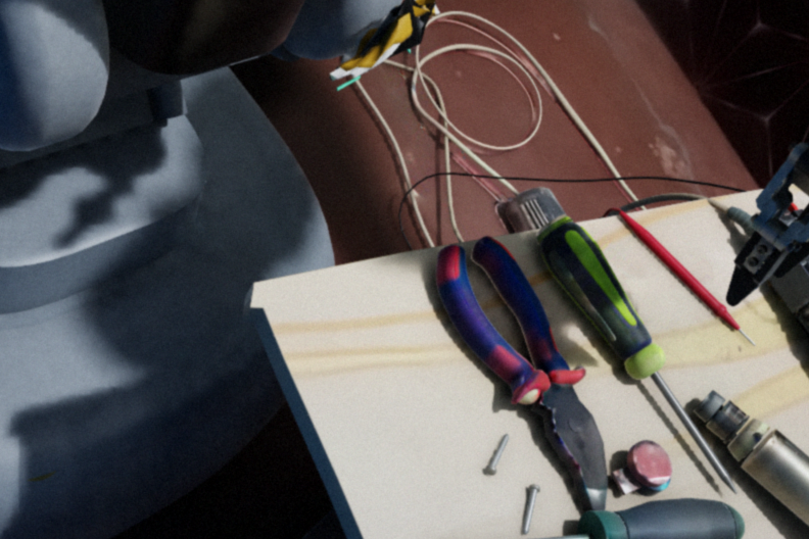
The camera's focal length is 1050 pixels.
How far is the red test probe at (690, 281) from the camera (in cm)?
77.5
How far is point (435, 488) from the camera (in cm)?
60.3
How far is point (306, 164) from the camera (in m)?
1.367
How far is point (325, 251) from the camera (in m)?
0.994
